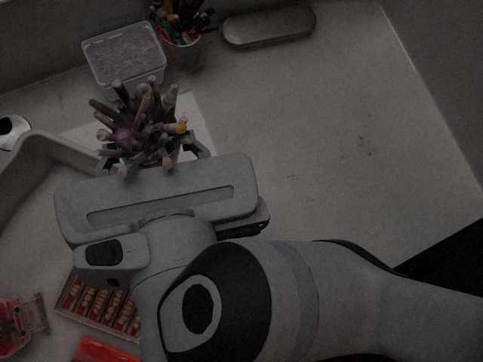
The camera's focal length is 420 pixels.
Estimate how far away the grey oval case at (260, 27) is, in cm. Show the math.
Actual span ≈ 17.5 cm
Opposite edges: (221, 35), (316, 16)
Apparent span = √((316 - 221)² + (35 - 16)²) = 97 px
Depth = focal length · actual span / apparent span = 420 · 17.5 / 97 = 75.8 cm
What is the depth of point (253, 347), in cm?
26.1
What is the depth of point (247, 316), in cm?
26.1
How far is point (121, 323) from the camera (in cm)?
62.2
